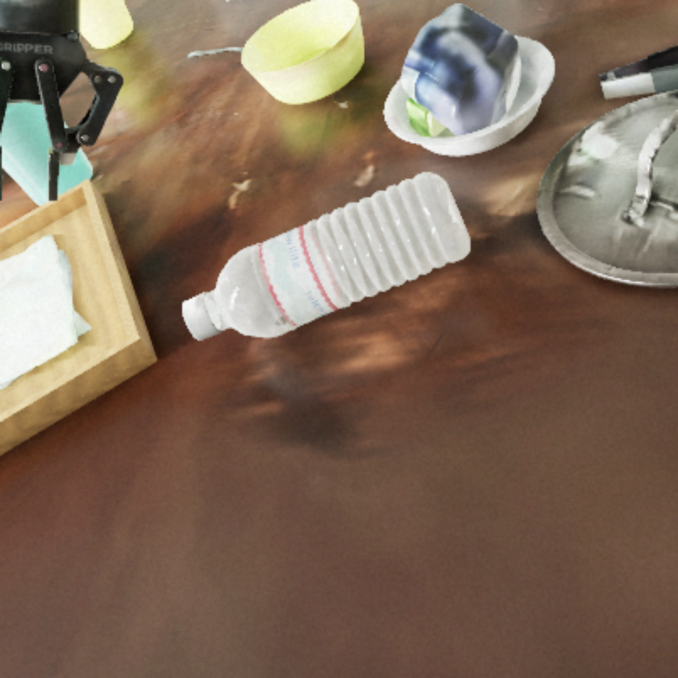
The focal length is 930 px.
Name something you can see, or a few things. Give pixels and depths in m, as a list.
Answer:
- small white bowl (532, 90): 0.712 m
- wooden tray (108, 366): 0.673 m
- clear water bottle (317, 265): 0.599 m

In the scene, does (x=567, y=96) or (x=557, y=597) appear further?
(x=567, y=96)

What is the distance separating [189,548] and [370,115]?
408 millimetres

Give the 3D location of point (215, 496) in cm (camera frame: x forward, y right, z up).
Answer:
(57.7, -7.4, -9.3)

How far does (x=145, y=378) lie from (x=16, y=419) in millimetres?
92

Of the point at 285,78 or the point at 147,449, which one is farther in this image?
the point at 285,78

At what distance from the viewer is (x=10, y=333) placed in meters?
0.763

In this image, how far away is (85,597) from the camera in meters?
0.566

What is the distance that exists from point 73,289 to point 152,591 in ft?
1.030

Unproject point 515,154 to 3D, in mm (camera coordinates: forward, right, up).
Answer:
(680, 131, 137)

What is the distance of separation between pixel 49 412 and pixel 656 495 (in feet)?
1.380

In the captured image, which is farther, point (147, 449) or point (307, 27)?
point (307, 27)

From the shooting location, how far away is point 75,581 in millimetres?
578

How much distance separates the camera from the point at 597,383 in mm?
517

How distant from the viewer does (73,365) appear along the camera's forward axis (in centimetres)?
70.8

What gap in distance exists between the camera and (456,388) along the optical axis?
0.556m

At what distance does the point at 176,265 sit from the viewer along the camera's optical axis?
0.757 m

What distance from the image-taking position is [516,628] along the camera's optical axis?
44.7 centimetres
